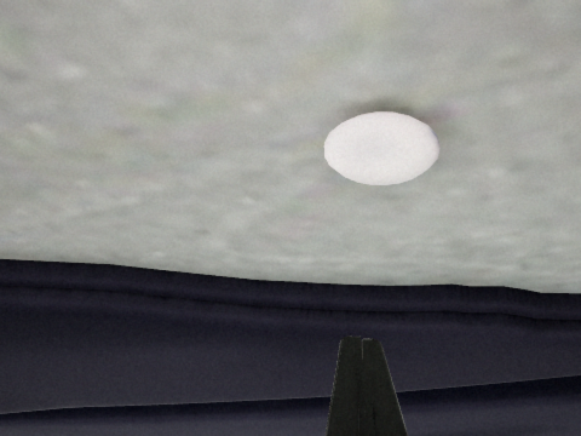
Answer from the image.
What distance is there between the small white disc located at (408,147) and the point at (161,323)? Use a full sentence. The distance from the small white disc located at (408,147) to the point at (161,323) is 3.8 inches.
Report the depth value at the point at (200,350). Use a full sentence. The distance from the camera to the point at (200,350) is 7.8 inches.
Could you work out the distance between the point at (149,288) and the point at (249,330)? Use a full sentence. Between the point at (149,288) and the point at (249,330), the distance is 1.2 inches.
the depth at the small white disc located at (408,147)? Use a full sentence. The small white disc located at (408,147) is at a depth of 4.3 inches.
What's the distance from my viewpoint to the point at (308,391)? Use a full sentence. The point at (308,391) is at a depth of 9.5 inches.
